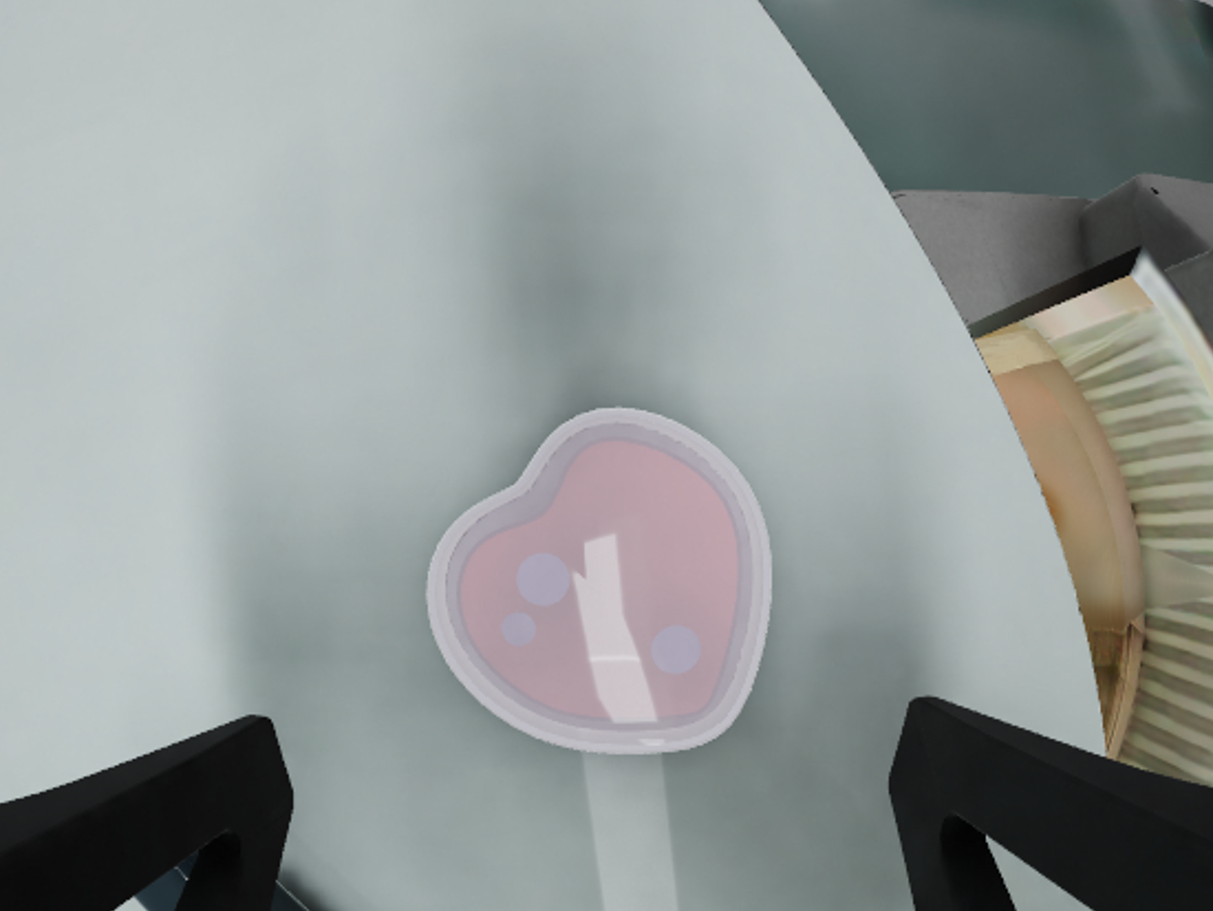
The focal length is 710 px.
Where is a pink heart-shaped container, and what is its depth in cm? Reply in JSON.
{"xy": [658, 567], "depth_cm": 10.4}
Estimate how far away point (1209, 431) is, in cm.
19.8
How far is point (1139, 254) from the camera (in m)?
0.189
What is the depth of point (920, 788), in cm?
7.0
